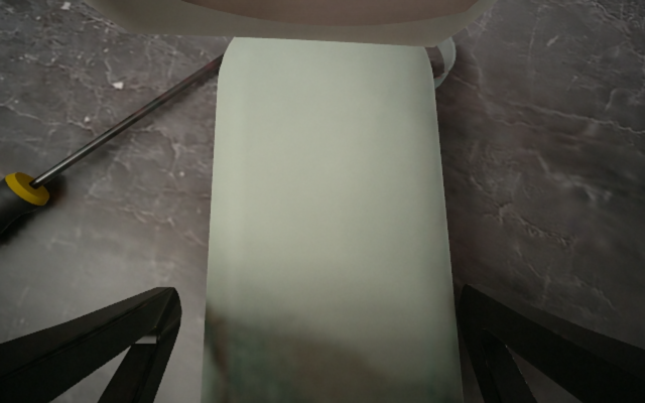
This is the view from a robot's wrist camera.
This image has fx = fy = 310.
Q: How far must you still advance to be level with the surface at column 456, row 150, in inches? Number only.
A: 2.2
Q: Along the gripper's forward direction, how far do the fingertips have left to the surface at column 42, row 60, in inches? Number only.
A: 3.1
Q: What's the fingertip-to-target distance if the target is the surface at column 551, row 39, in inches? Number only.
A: 6.4
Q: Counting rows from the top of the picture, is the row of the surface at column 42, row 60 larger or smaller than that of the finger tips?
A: smaller
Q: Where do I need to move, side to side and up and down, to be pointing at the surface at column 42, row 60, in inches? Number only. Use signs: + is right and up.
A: [-5.2, +3.0]
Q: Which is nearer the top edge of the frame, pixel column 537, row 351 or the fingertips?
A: the fingertips
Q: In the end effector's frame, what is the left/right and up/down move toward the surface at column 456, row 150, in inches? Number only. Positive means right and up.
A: [+2.4, +1.5]
